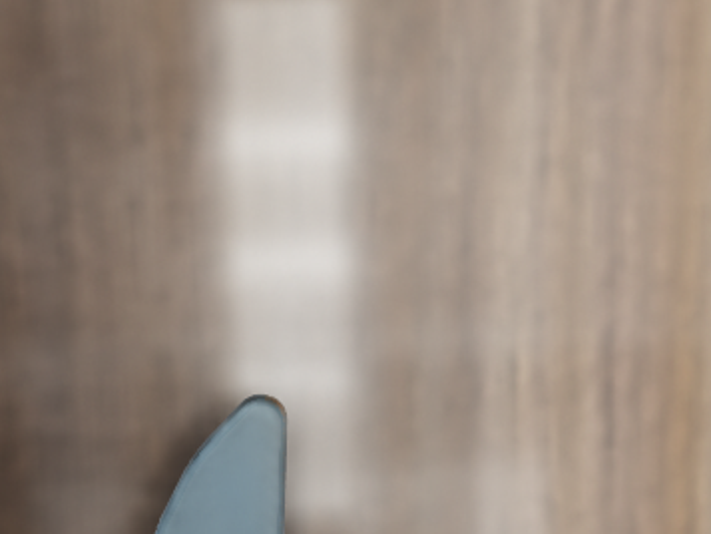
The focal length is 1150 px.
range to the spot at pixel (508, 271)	15 centimeters.
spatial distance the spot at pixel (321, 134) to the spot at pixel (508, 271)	3 centimeters.
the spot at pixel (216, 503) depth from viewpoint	14 centimeters.
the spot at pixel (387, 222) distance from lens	14 centimeters.
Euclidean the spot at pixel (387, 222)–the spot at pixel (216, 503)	4 centimeters.
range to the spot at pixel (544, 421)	15 centimeters.
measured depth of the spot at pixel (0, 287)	14 centimeters.
